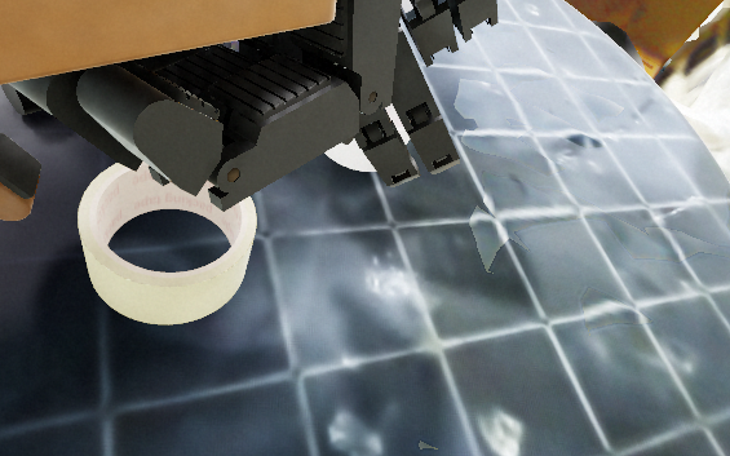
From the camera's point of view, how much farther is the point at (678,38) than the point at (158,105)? 111.8 centimeters
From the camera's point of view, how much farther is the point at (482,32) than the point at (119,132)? 51.8 centimeters
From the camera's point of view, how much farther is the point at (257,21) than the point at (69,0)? 2.7 centimeters
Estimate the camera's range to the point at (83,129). 12.0 centimeters
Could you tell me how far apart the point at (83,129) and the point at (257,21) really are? 5.3 centimeters
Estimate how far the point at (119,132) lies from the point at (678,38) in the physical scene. 145.8 centimeters
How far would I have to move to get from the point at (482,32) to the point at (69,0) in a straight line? 62.0 centimeters
